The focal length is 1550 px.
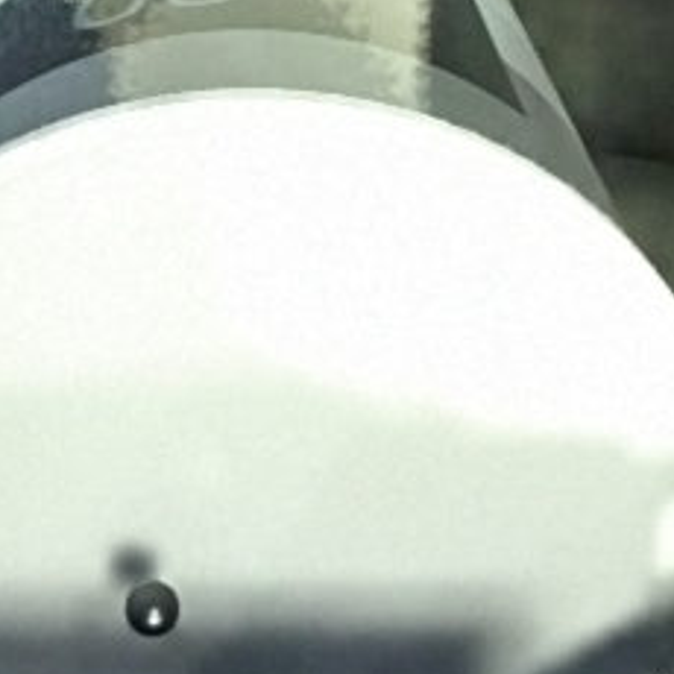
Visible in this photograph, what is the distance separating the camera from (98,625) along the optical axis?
4.96 inches

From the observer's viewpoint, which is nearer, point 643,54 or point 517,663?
point 517,663

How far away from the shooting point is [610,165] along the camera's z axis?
351mm

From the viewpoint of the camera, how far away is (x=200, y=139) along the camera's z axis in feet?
0.343

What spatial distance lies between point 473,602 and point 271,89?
46mm

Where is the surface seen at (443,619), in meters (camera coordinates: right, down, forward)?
(0.008, 0.022, 0.128)

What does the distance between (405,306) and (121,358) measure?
0.069 ft

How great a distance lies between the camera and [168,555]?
0.403 ft

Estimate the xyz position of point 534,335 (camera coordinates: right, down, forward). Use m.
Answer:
(0.014, 0.000, 0.114)

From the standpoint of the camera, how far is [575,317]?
11.4cm

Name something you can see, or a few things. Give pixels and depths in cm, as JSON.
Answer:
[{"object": "white canister", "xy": [402, 517], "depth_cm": 12.2}]

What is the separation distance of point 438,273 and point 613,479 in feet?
0.075

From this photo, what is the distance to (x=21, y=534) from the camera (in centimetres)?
12.1

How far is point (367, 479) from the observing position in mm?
120

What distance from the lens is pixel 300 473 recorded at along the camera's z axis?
0.392 ft
